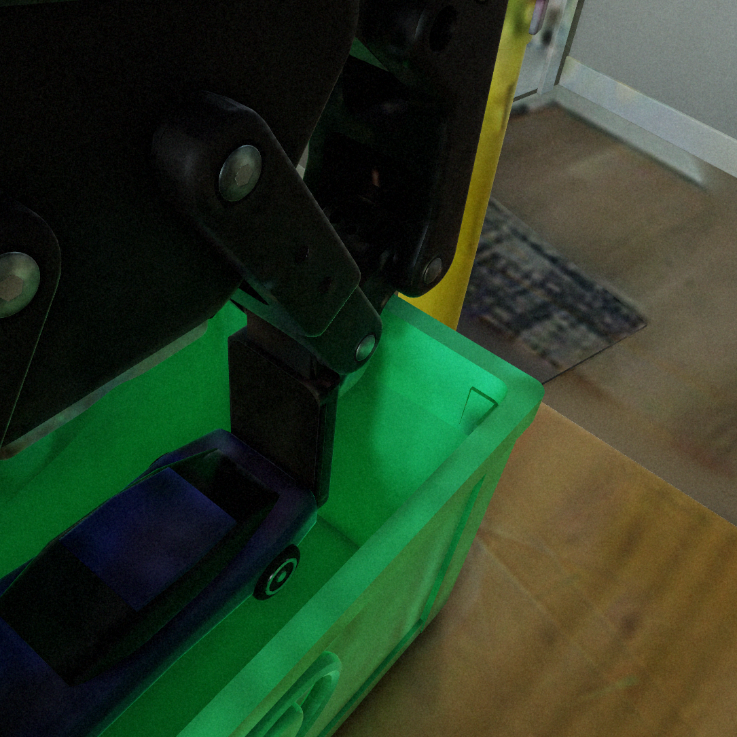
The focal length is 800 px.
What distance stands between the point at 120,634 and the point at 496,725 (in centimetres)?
8.8

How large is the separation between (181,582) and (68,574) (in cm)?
1.8

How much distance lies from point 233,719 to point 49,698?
0.04m

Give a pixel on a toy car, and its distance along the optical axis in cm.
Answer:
(139, 603), 12.5 cm

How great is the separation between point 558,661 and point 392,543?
90mm

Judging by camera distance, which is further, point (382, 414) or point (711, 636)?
point (711, 636)

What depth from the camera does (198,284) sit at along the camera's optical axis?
0.09m

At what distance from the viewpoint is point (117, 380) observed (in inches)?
3.61

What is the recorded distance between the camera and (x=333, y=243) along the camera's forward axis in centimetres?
10.0

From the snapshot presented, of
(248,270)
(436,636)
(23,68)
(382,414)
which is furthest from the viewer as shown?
(436,636)

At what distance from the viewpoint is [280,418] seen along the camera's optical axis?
0.480 ft

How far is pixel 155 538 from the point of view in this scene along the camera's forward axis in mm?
132

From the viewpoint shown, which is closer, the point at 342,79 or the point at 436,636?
the point at 342,79

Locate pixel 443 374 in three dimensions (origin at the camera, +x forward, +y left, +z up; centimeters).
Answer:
(14.6, -1.4, -0.1)

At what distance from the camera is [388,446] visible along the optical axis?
16.7 centimetres

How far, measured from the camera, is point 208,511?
0.456ft

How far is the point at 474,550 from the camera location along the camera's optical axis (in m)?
0.20

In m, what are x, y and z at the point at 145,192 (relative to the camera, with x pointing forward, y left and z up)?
(0.079, 0.022, 0.017)
